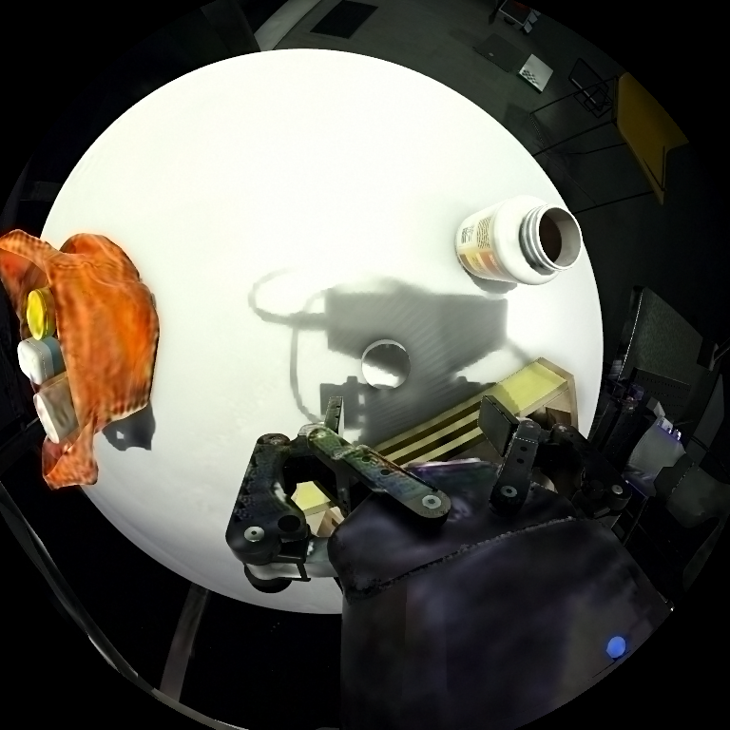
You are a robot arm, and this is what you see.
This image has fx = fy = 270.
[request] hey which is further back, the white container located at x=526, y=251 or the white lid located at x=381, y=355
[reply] white lid
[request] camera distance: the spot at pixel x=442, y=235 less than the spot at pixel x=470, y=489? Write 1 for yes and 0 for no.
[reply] 0
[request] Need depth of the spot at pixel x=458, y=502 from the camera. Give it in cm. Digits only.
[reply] 7.5
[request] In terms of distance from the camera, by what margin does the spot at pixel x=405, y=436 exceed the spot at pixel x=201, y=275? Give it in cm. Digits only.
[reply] 4.6
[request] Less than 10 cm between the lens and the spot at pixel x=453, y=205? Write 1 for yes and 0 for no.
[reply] 0
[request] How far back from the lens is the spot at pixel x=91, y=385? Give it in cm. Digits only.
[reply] 14.2
